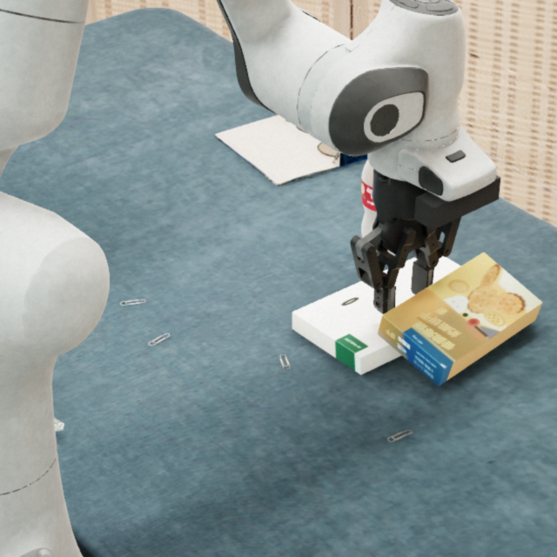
[request] Is distance camera to the point at <224, 47> smaller than 4m?
[reply] yes
[request] Tell me the distance from the viewpoint to the point at <104, 249>. Give it in meters.
[reply] The camera's distance to the point at <104, 249> comes out to 2.15m.
[request] Work out how far the point at <347, 89> is from the camera's viewpoint. Give it in meters.
[reply] From where the picture was taken, the point at <347, 89> is about 1.72m away.
[request] distance camera the point at <464, 203>
Give it in meters.
[reply] The point at <464, 203> lies at roughly 1.83m from the camera.
[request] Measured from the camera, is the point at <539, 446> farther than the point at <22, 339>?
[reply] yes
